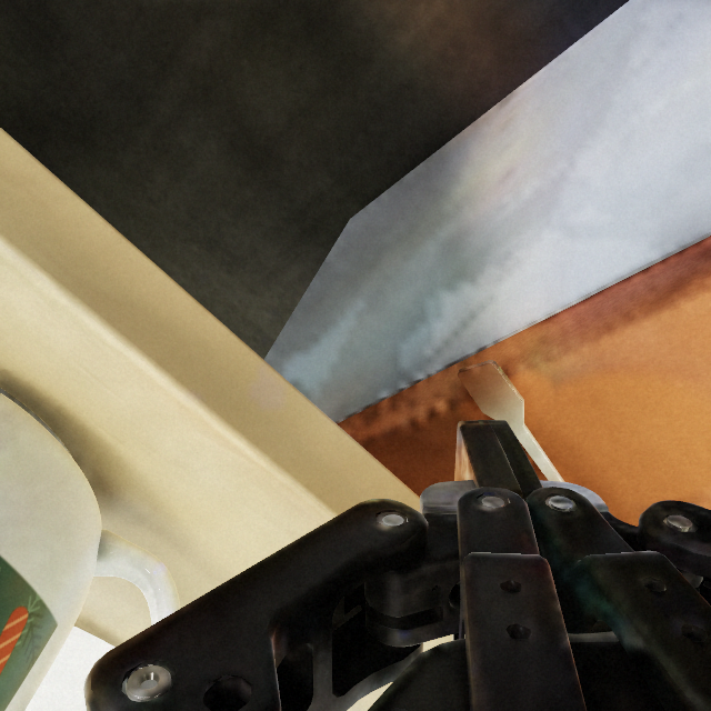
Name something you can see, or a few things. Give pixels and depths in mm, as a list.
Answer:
- flat utensil [487, 379]: 356 mm

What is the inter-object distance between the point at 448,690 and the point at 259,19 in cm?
89.5

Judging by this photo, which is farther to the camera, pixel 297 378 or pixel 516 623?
pixel 297 378

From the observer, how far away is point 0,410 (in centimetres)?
19.0

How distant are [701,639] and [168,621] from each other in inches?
2.64

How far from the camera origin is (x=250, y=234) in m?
1.077

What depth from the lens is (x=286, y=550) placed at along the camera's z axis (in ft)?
0.358

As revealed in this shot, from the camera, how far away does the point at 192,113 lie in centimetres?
96.8

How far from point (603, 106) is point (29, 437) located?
48.2 centimetres

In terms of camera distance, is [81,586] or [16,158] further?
[81,586]

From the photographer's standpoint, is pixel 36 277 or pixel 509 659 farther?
pixel 36 277

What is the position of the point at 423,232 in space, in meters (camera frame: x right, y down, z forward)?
(0.062, -0.112, 0.647)

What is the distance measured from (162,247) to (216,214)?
13.5 cm

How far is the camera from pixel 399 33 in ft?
2.663

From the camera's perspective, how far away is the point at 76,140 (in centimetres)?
106.3

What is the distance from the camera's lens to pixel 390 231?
0.743 metres

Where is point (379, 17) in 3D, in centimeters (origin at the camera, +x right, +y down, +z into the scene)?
(2.7, -38.5, 80.7)

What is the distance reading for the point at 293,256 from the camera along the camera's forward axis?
1.078m
